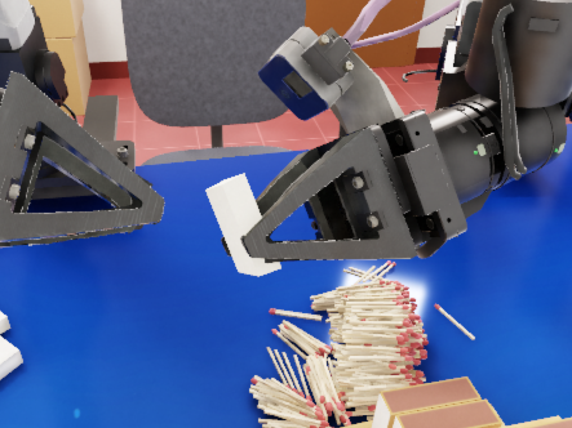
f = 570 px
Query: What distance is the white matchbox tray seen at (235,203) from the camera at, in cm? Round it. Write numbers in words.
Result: Twenty-eight centimetres.
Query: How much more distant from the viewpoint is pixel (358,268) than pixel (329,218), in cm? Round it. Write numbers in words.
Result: Seventeen centimetres.
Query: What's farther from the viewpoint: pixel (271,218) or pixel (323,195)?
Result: Pixel (323,195).
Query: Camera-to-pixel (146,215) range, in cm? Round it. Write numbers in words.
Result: Twenty-five centimetres.
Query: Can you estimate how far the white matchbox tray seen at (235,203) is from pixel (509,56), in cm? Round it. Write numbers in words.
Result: Sixteen centimetres.
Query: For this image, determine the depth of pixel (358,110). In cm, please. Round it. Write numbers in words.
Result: Thirty-three centimetres.
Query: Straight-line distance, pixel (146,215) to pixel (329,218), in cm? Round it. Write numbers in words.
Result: Thirteen centimetres.
